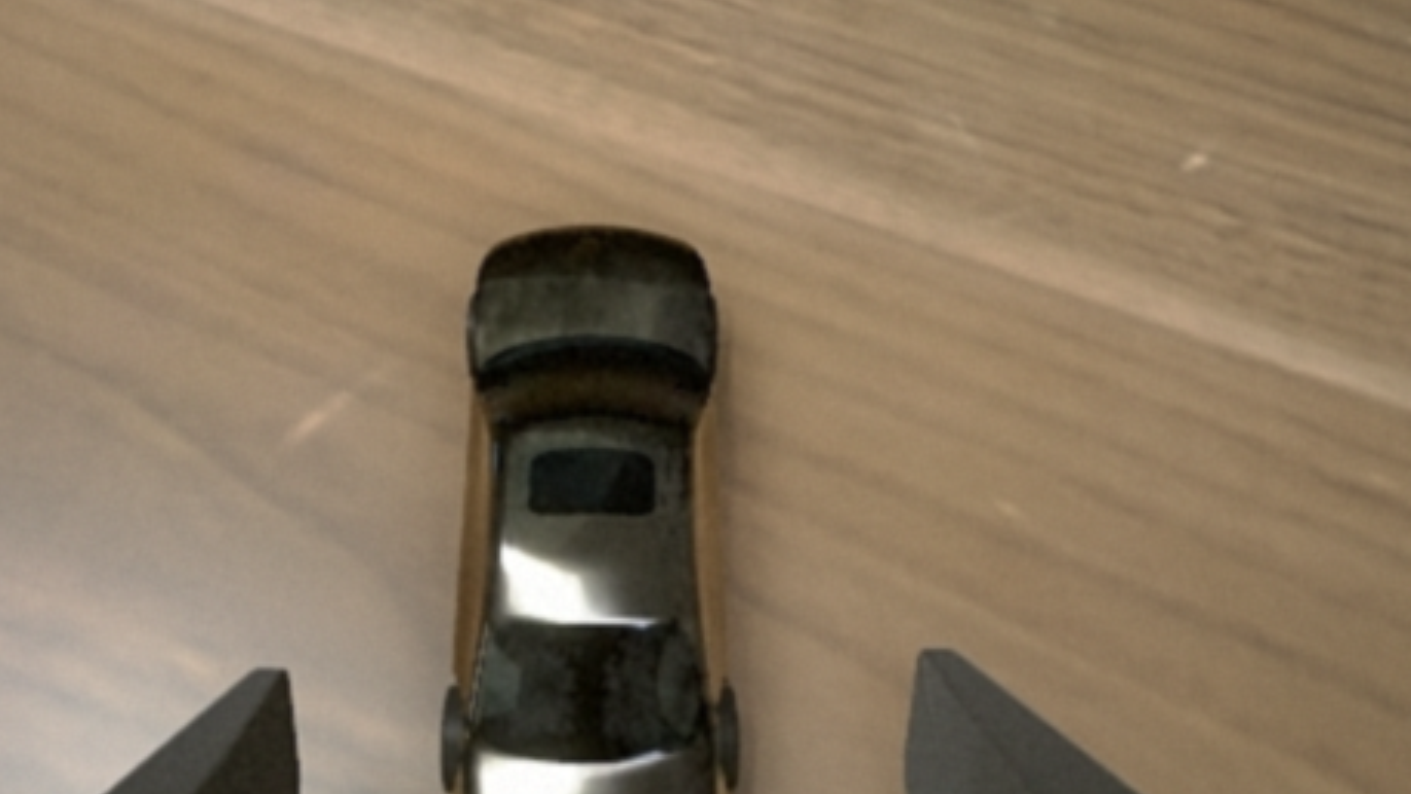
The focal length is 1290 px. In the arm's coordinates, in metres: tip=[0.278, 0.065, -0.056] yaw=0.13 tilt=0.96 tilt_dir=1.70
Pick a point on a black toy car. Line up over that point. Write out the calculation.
Black toy car: at (572, 539)
Where the gripper would land: (599, 742)
Offset right in the picture: about -0.003 m
Offset up in the picture: about 0.018 m
Picture right, in the arm's axes = (cos(yaw), sin(yaw)) = (cos(0.13), sin(0.13)) = (0.992, 0.130)
Picture up, in the arm's axes = (-sin(yaw), cos(yaw)) = (-0.130, 0.992)
Move = offset right * picture right + offset up * picture up = -0.003 * (0.992, 0.130) + 0.018 * (-0.130, 0.992) = (-0.005, 0.017) m
Target = tip + move = (0.278, 0.065) + (-0.005, 0.017) = (0.273, 0.082) m
Distance to move = sqrt((-0.005)^2 + 0.017^2) = 0.018 m
Already lined up (within 0.02 m)? 0.018 < 0.02, so yes
